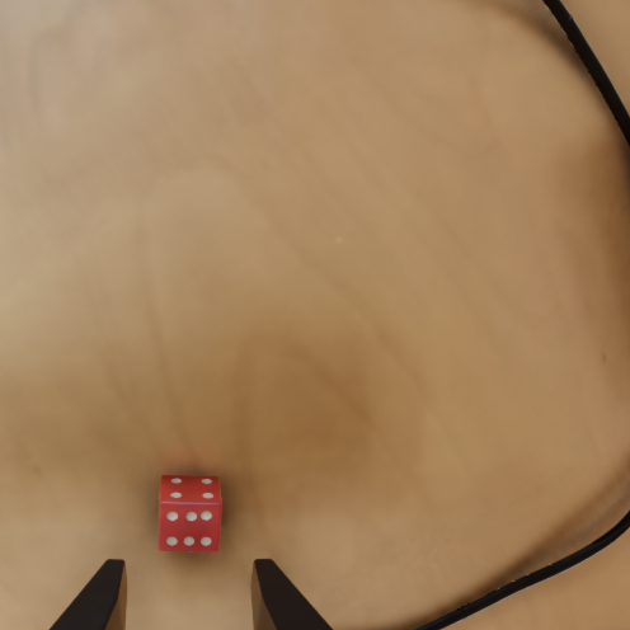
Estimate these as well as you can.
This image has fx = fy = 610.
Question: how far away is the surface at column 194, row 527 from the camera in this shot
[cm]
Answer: 13.5 cm

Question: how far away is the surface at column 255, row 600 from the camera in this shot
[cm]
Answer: 12.0 cm

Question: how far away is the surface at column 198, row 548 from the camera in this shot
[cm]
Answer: 13.6 cm

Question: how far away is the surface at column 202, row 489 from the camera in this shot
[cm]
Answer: 14.0 cm

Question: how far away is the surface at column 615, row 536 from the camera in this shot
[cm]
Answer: 17.2 cm

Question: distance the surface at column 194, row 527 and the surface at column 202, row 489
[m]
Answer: 0.010 m

